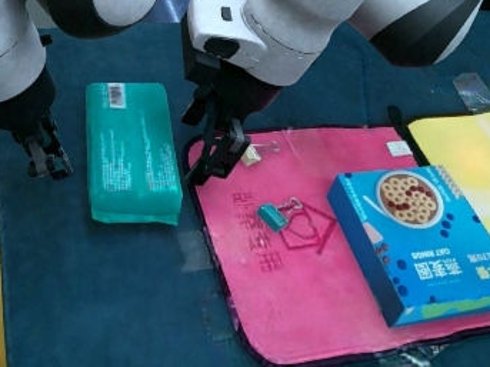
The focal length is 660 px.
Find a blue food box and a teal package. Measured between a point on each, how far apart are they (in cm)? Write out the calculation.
Blue food box: at (407, 277), depth ≈ 64.5 cm
Teal package: at (142, 156), depth ≈ 70.8 cm
Offset in the image plane ≈ 28.7 cm
Depth offset = 70.8 − 64.5 = 6.3 cm
Distance = √(offset in the image plane² + depth offset²) = √(28.7² + 6.3²) = 29.4 cm
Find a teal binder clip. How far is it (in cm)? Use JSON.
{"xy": [263, 210], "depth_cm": 71.7}
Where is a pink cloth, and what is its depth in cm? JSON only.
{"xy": [332, 312], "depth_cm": 65.5}
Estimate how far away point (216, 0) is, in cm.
63.8
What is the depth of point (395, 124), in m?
0.86
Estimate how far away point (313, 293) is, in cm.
66.7
